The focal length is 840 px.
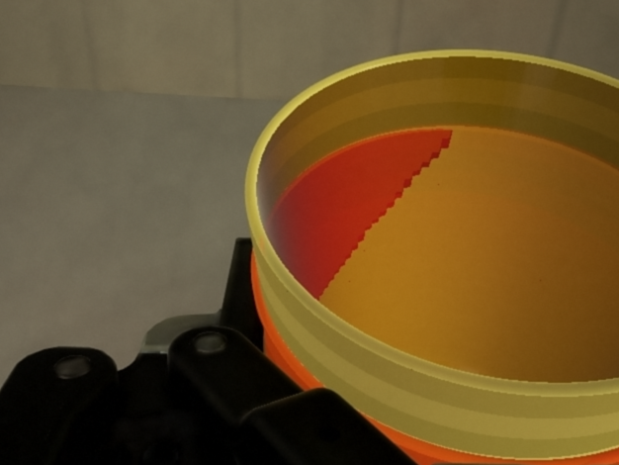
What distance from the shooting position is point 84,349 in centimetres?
11.7

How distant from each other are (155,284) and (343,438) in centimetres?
18.4

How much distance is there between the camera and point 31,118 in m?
0.340

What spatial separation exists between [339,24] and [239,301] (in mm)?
224

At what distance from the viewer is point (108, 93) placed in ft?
1.169

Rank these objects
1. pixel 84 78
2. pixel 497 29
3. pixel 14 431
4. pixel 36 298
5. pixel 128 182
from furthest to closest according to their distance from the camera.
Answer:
1. pixel 84 78
2. pixel 497 29
3. pixel 128 182
4. pixel 36 298
5. pixel 14 431

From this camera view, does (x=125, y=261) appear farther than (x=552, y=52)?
No

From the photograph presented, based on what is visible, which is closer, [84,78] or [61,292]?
[61,292]

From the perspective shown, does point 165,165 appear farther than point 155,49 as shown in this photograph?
No

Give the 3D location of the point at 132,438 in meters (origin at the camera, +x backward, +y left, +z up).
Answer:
(-0.112, 0.024, -0.028)

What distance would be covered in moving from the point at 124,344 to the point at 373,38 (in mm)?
165

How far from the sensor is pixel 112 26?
1.120ft

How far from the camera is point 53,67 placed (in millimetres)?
356

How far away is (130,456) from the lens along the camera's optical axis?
0.371 ft

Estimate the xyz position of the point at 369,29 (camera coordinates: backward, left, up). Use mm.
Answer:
(-337, -24, 82)

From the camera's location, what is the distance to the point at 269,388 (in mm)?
108

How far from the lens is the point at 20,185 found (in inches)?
12.03

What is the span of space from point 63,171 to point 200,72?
76 mm

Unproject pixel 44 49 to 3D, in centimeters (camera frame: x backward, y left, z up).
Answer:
(-35.0, 11.3, 7.7)

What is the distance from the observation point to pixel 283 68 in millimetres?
350

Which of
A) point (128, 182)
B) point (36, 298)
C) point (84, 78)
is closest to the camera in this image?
point (36, 298)

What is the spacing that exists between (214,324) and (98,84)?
251 millimetres

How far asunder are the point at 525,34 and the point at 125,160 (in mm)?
166
